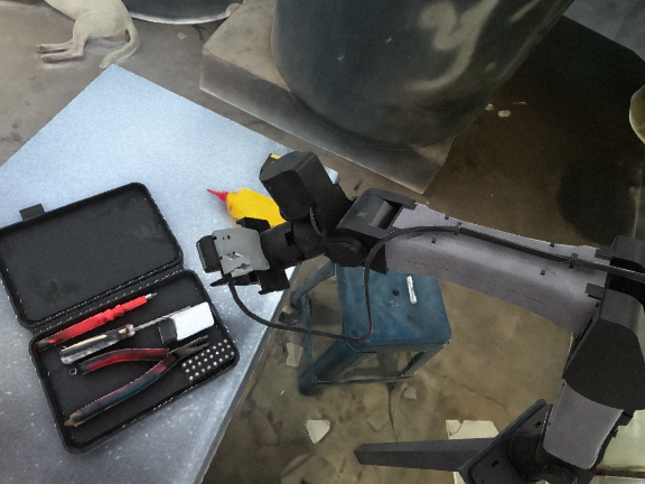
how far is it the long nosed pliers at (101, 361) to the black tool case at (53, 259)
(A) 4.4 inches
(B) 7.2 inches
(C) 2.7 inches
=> (B)
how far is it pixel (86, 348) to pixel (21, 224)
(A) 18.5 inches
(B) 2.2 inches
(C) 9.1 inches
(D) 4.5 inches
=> (C)
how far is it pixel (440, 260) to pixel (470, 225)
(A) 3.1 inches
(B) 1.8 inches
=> (B)
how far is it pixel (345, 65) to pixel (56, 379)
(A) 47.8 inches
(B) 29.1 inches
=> (A)
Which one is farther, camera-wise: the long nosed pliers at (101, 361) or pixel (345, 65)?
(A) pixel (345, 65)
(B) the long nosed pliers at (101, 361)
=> (A)
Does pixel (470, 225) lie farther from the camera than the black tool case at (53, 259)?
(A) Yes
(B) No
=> (B)
